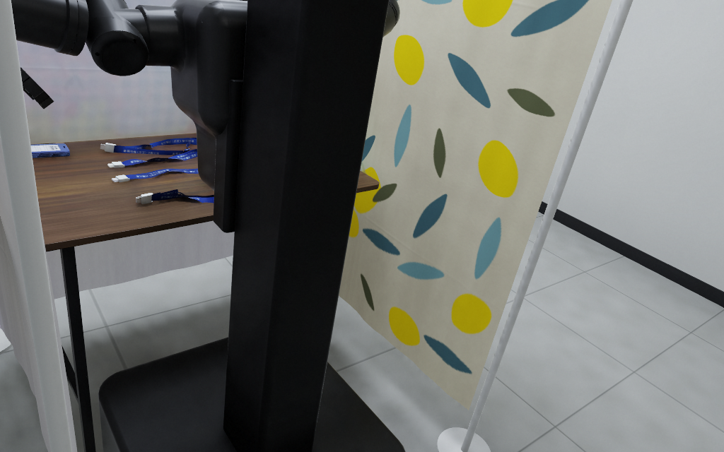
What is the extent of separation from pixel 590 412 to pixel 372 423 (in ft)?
3.490

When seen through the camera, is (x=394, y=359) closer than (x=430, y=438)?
No

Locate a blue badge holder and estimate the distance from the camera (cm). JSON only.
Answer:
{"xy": [53, 150], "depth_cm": 144.6}

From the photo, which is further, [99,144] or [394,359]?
[394,359]

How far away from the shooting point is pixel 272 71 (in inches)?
30.69

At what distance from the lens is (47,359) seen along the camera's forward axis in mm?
616

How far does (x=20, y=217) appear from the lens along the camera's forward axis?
0.529m

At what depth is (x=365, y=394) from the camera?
6.038 feet

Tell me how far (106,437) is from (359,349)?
99.8cm

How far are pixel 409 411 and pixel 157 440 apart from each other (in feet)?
2.985

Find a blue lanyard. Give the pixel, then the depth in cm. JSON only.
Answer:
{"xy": [201, 199], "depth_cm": 134.8}

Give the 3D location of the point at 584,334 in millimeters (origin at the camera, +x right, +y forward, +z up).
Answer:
(1038, 2399, -507)

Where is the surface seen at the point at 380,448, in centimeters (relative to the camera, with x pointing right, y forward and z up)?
(4.4, 125.1, -54.2)

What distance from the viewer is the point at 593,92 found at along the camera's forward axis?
114.5 centimetres

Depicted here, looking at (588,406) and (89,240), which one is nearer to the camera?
(89,240)

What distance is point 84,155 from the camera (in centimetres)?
149.0

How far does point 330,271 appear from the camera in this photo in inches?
37.46

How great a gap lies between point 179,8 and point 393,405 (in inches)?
56.60

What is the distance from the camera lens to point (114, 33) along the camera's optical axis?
2.629ft
